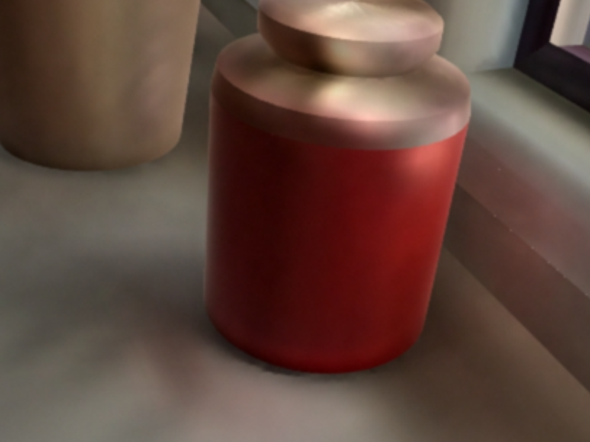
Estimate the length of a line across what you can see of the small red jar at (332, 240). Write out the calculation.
True size ≈ 4.7 cm
Edge pixels: (206, 225), (440, 254)
Size in pixels = sqrt((440 - 206)^2 + (254 - 225)^2) = 236 px
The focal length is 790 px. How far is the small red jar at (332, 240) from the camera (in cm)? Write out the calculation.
Depth = focal length * true size / size in pixels = 790 * 4.7 / 236 = 15.7 cm
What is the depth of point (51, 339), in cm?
16.2
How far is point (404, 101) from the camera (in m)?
0.13
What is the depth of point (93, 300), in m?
0.17
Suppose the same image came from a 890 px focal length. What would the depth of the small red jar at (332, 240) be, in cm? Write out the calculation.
Depth = focal length * true size / size in pixels = 890 * 4.7 / 236 = 17.7 cm
